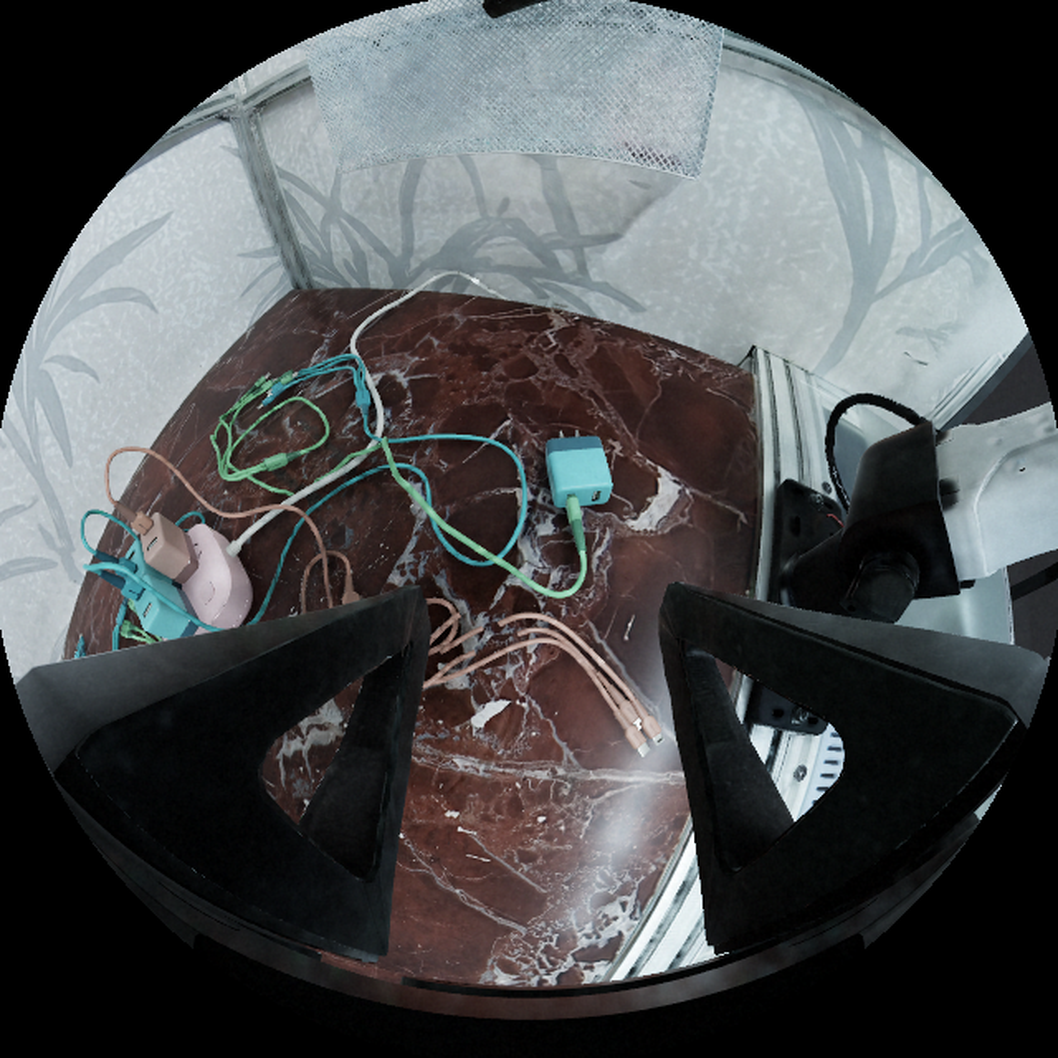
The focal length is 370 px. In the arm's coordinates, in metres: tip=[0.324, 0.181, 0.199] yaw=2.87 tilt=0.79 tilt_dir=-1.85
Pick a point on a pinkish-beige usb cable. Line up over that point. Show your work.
Pinkish-beige usb cable: at (630, 713)
Where the gripper would land: (533, 662)
Offset right in the picture ≈ 0.059 m
Offset up in the picture ≈ -0.034 m
Picture right, in the arm's axes = (cos(yaw), sin(yaw)) = (cos(2.87), sin(2.87)) = (-0.963, 0.268)
Picture up, in the arm's axes = (-sin(yaw), cos(yaw)) = (-0.268, -0.963)
Move = offset right × picture right + offset up × picture up = 0.059 × (-0.963, 0.268) + (-0.034) × (-0.268, -0.963) = (-0.048, 0.049) m
Target = tip + move = (0.324, 0.181) + (-0.048, 0.049) = (0.276, 0.230) m
Length of the move = √((-0.048)² + 0.049²) = 0.069 m
Lined up to begin with (within 0.02 m)? 0.069 ≥ 0.02, so no
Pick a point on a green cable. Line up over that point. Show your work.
Green cable: at (265, 465)
Where the gripper would land: (533, 662)
Offset right in the picture ≈ -0.229 m
Offset up in the picture ≈ 0.142 m
Picture right, in the arm's axes = (cos(yaw), sin(yaw)) = (cos(2.87), sin(2.87)) = (-0.963, 0.268)
Picture up, in the arm's axes = (-sin(yaw), cos(yaw)) = (-0.268, -0.963)
Move = offset right × picture right + offset up × picture up = -0.229 × (-0.963, 0.268) + 0.142 × (-0.268, -0.963) = (0.182, -0.198) m
Target = tip + move = (0.324, 0.181) + (0.182, -0.198) = (0.506, -0.017) m
Length of the move = √(0.182² + (-0.198)²) = 0.269 m
Lined up to begin with (within 0.02 m)? 0.269 ≥ 0.02, so no
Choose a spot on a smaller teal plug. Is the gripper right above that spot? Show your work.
Smaller teal plug: at (571, 481)
Where the gripper would land: (533, 662)
Offset right in the picture ≈ 0.025 m
Offset up in the picture ≈ 0.114 m
Picture right, in the arm's axes = (cos(yaw), sin(yaw)) = (cos(2.87), sin(2.87)) = (-0.963, 0.268)
Picture up, in the arm's axes = (-sin(yaw), cos(yaw)) = (-0.268, -0.963)
Move = offset right × picture right + offset up × picture up = 0.025 × (-0.963, 0.268) + 0.114 × (-0.268, -0.963) = (-0.055, -0.103) m
Target = tip + move = (0.324, 0.181) + (-0.055, -0.103) = (0.269, 0.078) m
Length of the move = √((-0.055)² + (-0.103)²) = 0.117 m
Lined up (within 0.02 m)? 0.117 ≥ 0.02, so no
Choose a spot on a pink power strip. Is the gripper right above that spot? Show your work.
Pink power strip: at (217, 607)
Where the gripper would land: (533, 662)
Offset right in the picture ≈ -0.232 m
Offset up in the picture ≈ 0.015 m
Picture right, in the arm's axes = (cos(yaw), sin(yaw)) = (cos(2.87), sin(2.87)) = (-0.963, 0.268)
Picture up, in the arm's axes = (-sin(yaw), cos(yaw)) = (-0.268, -0.963)
Move = offset right × picture right + offset up × picture up = -0.232 × (-0.963, 0.268) + 0.015 × (-0.268, -0.963) = (0.219, -0.077) m
Target = tip + move = (0.324, 0.181) + (0.219, -0.077) = (0.543, 0.104) m
Length of the move = √(0.219² + (-0.077)²) = 0.232 m
Lined up (within 0.02 m)? 0.232 ≥ 0.02, so no
